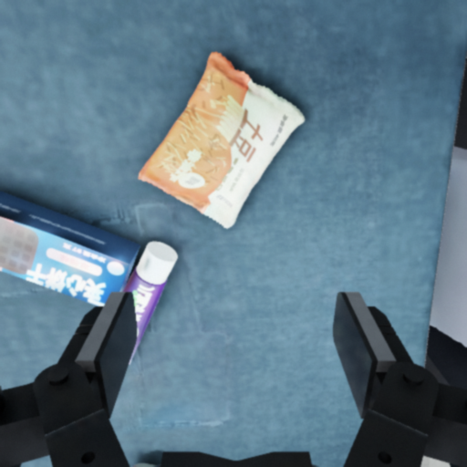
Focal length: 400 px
How far do the fingertips need to slide left or right to match up with the orange snack pack located at (199,159) (centimeters)?

left: 3.1 cm

How would you describe where point (190,14) is, relative to the fingers, on all three gripper axes (centimeters)?

left: 3.7 cm, up: 11.7 cm, forward: 26.2 cm

left/right distance from the fingertips to point (367,179)
Give it in centimeters.

right: 13.1 cm

